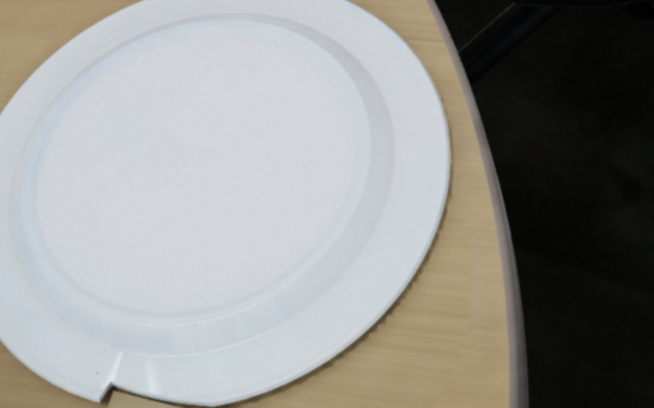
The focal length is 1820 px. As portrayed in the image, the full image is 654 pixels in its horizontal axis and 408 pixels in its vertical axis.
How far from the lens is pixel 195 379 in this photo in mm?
638

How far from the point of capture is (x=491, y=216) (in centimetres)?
65.2

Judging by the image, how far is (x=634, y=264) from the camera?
4.738ft

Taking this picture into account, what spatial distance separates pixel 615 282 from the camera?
4.724ft

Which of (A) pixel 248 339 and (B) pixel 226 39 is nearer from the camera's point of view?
(A) pixel 248 339

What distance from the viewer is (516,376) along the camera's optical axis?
0.619m

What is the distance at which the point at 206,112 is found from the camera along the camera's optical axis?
68.9 cm

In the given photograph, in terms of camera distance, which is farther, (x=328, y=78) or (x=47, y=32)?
(x=47, y=32)

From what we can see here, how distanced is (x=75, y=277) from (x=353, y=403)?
0.376 ft

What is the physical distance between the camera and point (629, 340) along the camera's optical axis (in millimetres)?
1411

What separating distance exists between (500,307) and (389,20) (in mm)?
136

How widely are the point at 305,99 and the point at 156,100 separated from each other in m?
0.059

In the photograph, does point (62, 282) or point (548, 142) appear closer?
point (62, 282)

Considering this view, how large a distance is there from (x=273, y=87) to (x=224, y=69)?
0.074ft

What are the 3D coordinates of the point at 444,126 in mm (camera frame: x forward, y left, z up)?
(672, -43, 29)

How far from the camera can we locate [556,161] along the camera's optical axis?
1.510m

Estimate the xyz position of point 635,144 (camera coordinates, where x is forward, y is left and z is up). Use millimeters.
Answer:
(1500, -255, 49)
